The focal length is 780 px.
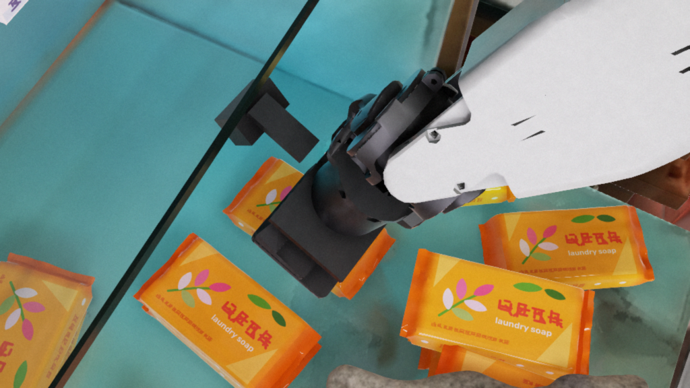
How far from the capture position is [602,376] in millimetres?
499

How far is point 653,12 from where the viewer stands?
13.14 inches

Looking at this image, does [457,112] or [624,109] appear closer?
[624,109]

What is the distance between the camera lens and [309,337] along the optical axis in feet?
1.847

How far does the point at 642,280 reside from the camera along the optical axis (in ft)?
2.032

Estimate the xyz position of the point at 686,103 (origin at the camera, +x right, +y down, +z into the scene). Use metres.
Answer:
(0.152, -0.040, 0.345)

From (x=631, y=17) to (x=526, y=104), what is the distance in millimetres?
58

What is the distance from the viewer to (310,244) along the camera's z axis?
52.1 centimetres

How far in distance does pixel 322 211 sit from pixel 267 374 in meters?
0.123

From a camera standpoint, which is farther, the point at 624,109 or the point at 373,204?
the point at 373,204

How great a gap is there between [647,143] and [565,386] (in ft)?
0.645

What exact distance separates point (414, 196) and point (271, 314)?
0.205 meters

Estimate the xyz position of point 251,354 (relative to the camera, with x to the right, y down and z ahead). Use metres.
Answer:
(-0.066, 0.113, 0.544)

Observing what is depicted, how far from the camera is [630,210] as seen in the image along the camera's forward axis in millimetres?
641

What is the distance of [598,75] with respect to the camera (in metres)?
0.348

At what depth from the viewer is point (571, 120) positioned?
0.359m
